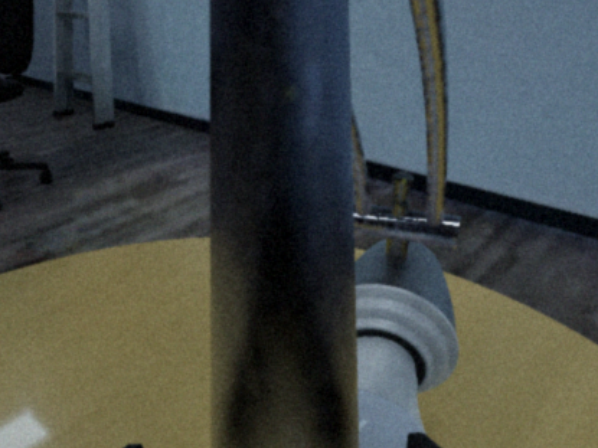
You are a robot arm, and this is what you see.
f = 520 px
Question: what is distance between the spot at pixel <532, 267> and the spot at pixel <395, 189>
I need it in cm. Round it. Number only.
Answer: 183

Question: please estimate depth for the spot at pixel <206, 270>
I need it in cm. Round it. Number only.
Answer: 45

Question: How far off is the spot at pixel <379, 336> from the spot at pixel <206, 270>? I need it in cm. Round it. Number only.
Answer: 28

